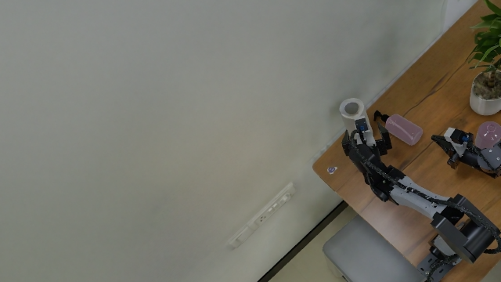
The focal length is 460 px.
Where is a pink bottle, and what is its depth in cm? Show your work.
Pixel: (403, 131)
Edge pixels: (387, 119), (419, 138)
Apparent size = √((419 - 387)² + (138 - 119)²) = 37 px
Actual size ≈ 11.7 cm
Distance from the camera = focal length × actual size / apparent size = 460 × 11.7 / 37 = 145.5 cm
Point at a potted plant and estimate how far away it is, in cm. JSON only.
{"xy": [482, 92], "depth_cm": 139.0}
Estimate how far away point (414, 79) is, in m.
1.585
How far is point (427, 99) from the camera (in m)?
1.544
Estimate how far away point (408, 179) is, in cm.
113.9
